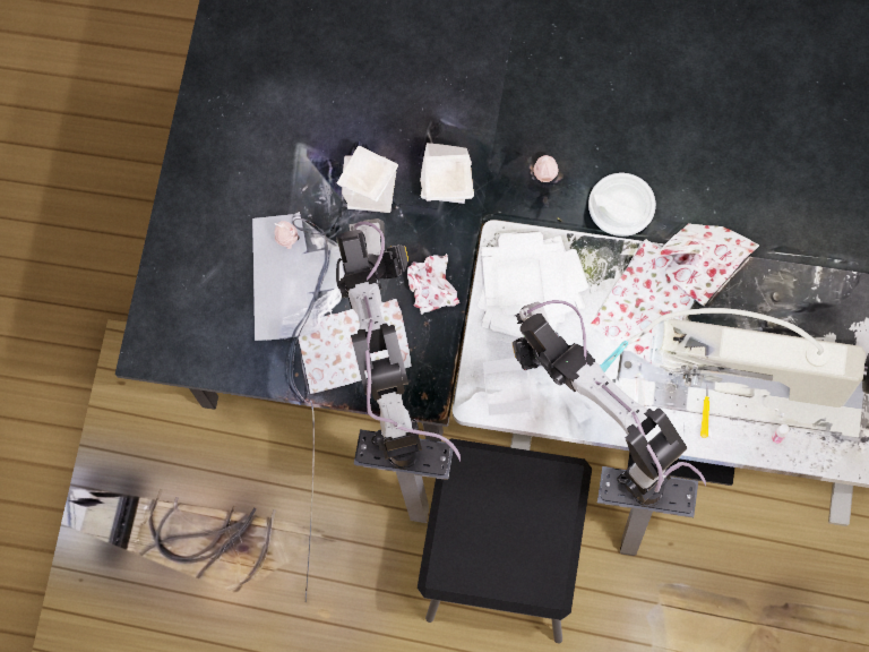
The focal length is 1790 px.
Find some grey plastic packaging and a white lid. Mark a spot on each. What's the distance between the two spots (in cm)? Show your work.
Grey plastic packaging: pixel (298, 269), depth ≈ 409.4 cm
White lid: pixel (633, 204), depth ≈ 410.3 cm
Gap in the image plane ≈ 78.3 cm
Depth gap = 410.3 - 409.4 = 0.9 cm
Straight-line distance = √(gap in the image plane² + depth gap²) = √(78.3² + 0.9²) = 78.3 cm
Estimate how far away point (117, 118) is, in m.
4.981
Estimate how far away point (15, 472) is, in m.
4.703
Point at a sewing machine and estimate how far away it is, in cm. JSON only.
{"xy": [762, 358], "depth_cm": 371.3}
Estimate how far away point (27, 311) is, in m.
4.830
